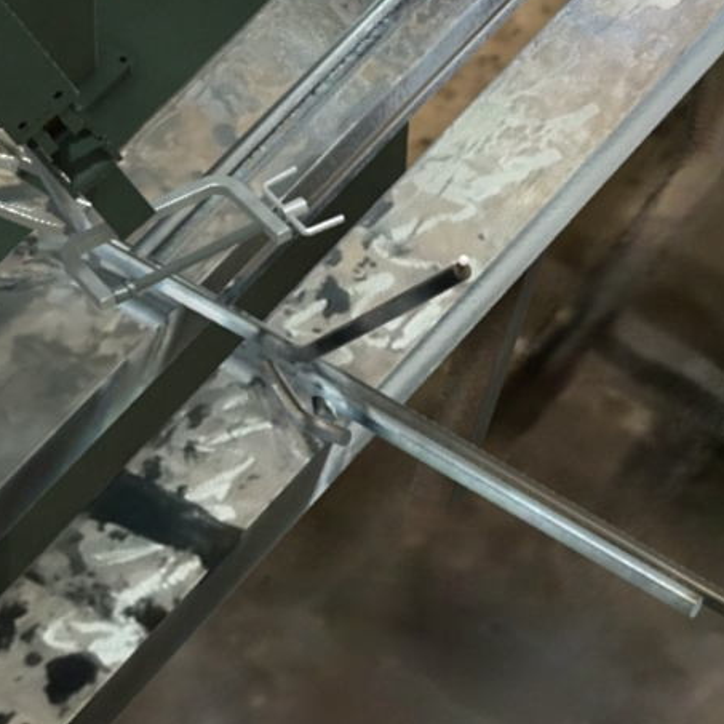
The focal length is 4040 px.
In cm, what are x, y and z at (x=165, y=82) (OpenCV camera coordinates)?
(-15.1, -21.6, 310.7)

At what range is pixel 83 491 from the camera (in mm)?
3041

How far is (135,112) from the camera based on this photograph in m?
3.085

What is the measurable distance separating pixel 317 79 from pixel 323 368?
0.690ft

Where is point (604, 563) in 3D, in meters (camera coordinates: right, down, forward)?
(0.126, 0.105, 2.100)

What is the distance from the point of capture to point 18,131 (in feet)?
6.432

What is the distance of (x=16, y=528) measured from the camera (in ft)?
9.738

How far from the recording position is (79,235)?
6.870ft

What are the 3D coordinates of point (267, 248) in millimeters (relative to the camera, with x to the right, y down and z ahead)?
(-52, -62, 2215)

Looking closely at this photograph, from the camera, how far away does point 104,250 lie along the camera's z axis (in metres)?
2.210

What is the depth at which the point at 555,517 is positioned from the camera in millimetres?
2112

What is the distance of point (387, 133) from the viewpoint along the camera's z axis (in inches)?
89.61

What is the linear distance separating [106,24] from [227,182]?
105.0 cm

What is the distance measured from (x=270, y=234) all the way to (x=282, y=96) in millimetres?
215

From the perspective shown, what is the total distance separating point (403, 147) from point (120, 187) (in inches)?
47.63

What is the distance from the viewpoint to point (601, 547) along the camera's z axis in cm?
210.1
